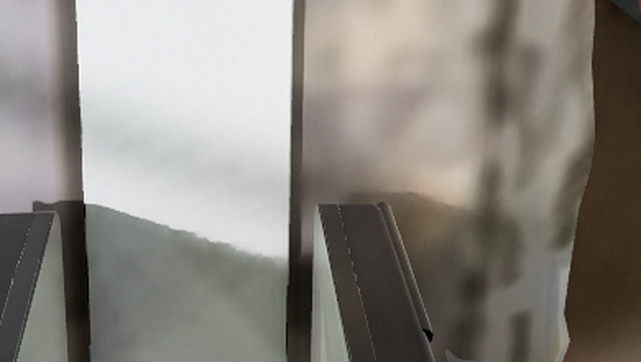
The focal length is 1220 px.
**What distance is point <446, 46> from the camera at?**
0.113 metres

**What is the distance between the camera and point <255, 127>?**
0.112 metres

**please estimate depth for point <459, 331>**
0.125 metres

**distance from point <354, 132> to point <630, 181>?**
0.976 metres

**how far away is point <459, 331> from point <114, 280>**
0.035 metres

